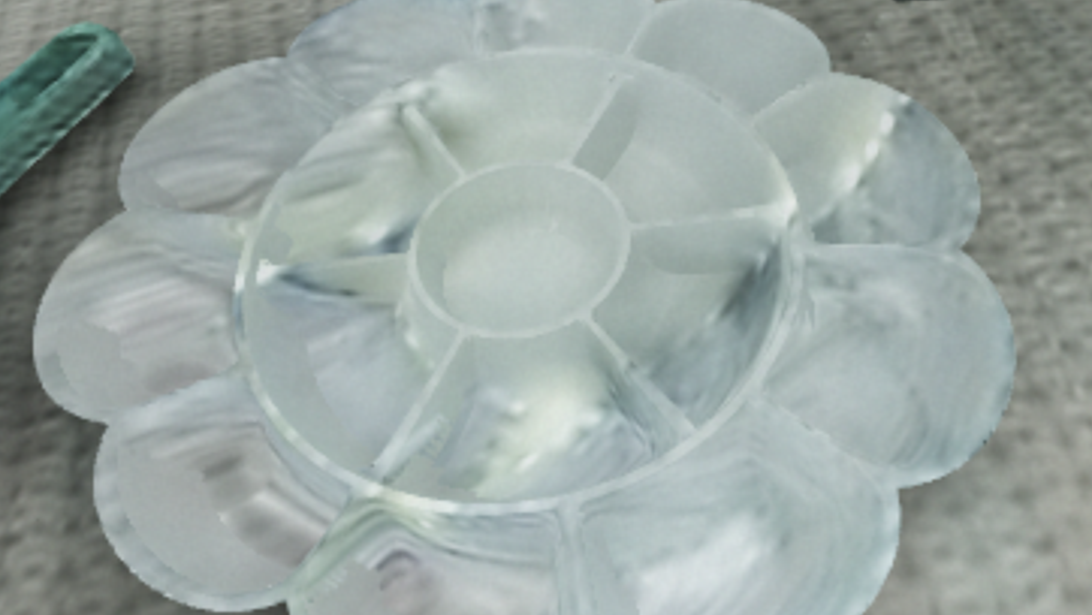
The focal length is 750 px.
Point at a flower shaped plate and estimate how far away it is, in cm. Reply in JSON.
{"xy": [499, 200], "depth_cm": 15.6}
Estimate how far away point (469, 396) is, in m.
0.135
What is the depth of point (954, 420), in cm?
11.5
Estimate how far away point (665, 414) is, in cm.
11.9
